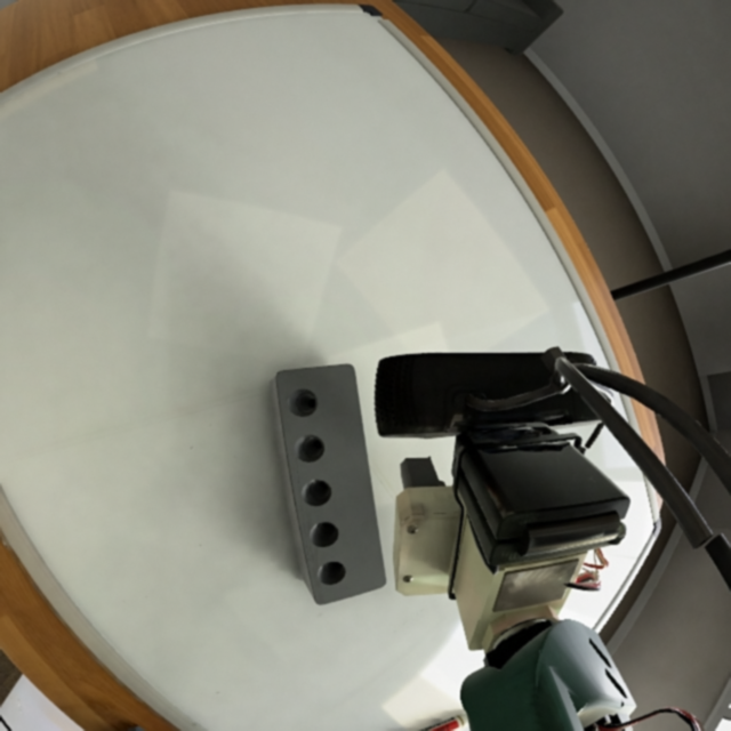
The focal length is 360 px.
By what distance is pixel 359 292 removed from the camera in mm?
263

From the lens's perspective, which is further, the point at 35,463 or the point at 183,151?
the point at 183,151

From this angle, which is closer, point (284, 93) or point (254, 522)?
point (254, 522)

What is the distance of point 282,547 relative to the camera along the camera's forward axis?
216mm

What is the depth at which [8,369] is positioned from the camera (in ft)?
0.526

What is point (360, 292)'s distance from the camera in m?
0.263

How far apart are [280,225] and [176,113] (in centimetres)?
14.9

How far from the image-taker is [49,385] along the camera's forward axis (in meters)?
0.173

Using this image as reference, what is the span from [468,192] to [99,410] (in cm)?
36.5

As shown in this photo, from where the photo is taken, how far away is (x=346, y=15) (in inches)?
12.56

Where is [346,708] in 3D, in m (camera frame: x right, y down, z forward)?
(-0.016, 0.285, 0.206)

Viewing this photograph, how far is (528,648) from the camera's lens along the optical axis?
6.5 cm

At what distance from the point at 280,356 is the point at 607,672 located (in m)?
0.237

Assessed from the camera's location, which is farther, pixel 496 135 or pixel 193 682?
pixel 496 135

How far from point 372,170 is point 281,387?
209 mm

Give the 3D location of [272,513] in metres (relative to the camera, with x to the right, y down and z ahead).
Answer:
(-0.060, 0.096, 0.217)

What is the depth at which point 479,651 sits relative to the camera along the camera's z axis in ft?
0.842
